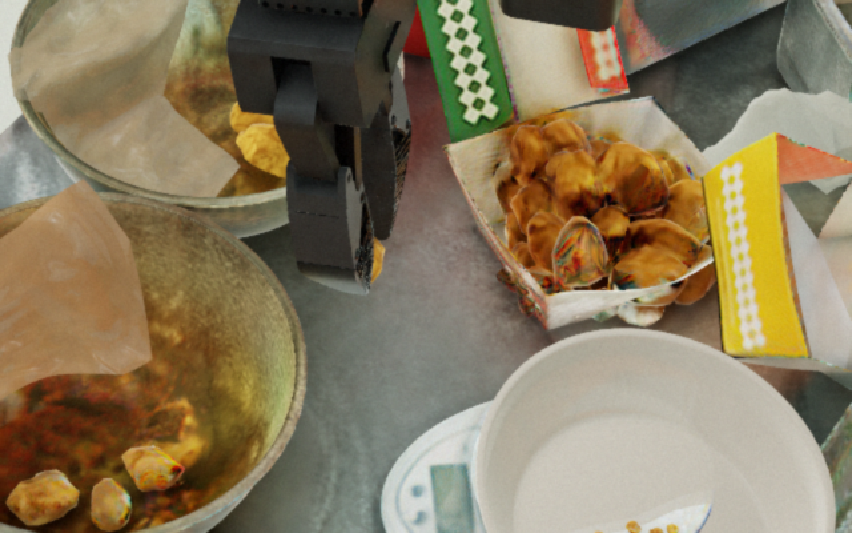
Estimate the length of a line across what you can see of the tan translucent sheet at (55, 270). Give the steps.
True size ≈ 8.3 cm
Endpoints: (42, 206), (77, 374)
Apparent size = √((77 - 42)² + (374 - 206)²) = 172 px
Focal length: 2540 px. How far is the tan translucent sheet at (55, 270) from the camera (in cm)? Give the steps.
Distance from the camera = focal length × true size / apparent size = 2540 × 8.3 / 172 = 122.6 cm
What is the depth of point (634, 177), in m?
1.250
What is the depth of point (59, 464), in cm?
119.9
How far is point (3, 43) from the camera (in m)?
2.477
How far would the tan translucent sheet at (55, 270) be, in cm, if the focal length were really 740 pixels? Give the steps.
Distance from the camera = focal length × true size / apparent size = 740 × 8.3 / 172 = 35.7 cm
